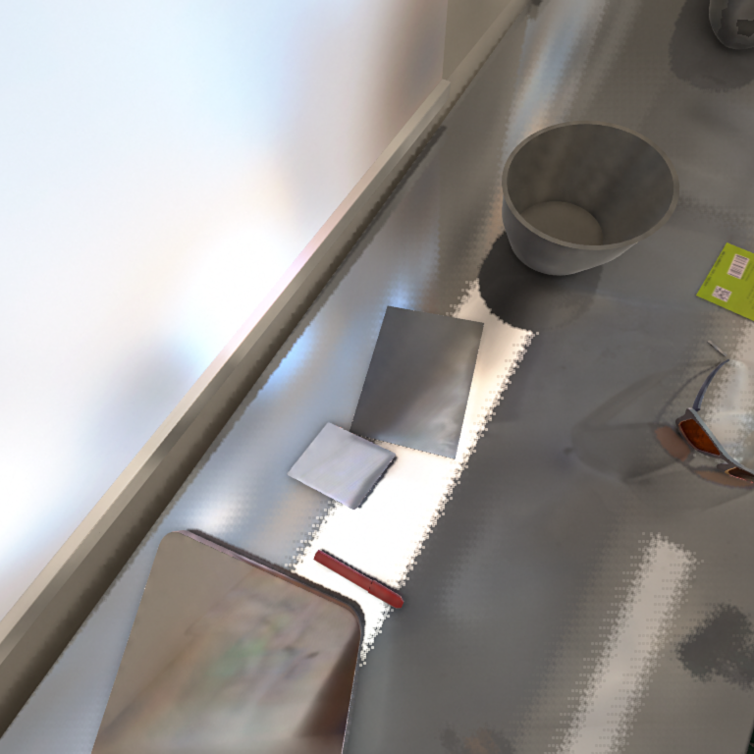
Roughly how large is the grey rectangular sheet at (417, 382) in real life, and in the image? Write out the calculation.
Real size: about 21.8 cm
Edges: (402, 445), (435, 314)
Size in the image = sqrt((435 - 402)^2 + (445 - 314)^2) = 135 px
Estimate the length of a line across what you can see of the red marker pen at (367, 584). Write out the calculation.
Real size: about 12.8 cm
Edges: (315, 554), (402, 604)
Size in the image = sqrt((402 - 315)^2 + (604 - 554)^2) = 100 px
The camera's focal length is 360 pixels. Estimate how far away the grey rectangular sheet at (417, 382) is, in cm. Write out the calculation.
Depth = focal length * real size / size in the image = 360 * 21.8 / 135 = 58.1 cm
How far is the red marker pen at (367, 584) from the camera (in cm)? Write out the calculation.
Depth = focal length * real size / size in the image = 360 * 12.8 / 100 = 46.1 cm
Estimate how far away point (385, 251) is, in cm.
64.2
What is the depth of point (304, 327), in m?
0.611
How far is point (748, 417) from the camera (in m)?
0.490
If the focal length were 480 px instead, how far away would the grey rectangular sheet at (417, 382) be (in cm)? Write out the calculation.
Depth = focal length * real size / size in the image = 480 * 21.8 / 135 = 77.5 cm
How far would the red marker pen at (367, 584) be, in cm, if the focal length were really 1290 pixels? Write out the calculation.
Depth = focal length * real size / size in the image = 1290 * 12.8 / 100 = 165.1 cm
